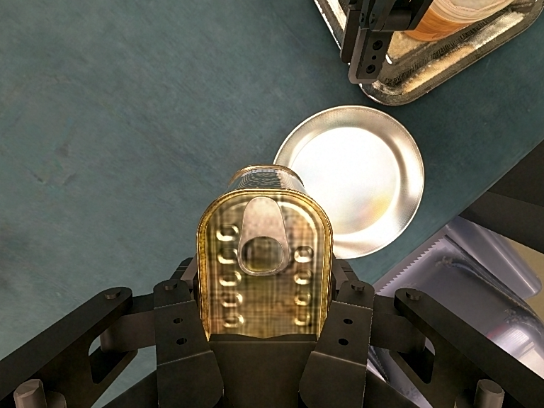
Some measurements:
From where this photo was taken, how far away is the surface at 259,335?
It's roughly 5.1 in from the lens.
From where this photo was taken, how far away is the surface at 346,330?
It's roughly 3.1 in from the lens.
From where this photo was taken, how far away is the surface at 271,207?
It's roughly 4.5 in from the lens.
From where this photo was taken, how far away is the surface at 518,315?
It's roughly 14.1 in from the lens.
